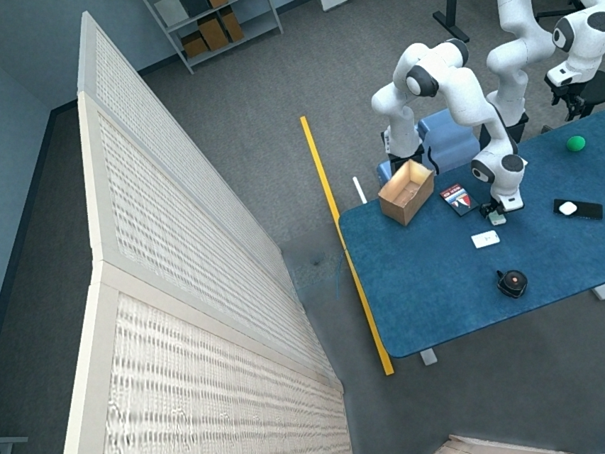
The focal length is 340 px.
The brown cardboard box at (418, 182): more than 2000mm from the lens or not? Return a boolean.
false
Point (258, 333): more than 1400mm from the lens or not? Return a boolean.
false
The black kettle at (516, 294): more than 2400mm from the lens or not? Return a boolean.
false
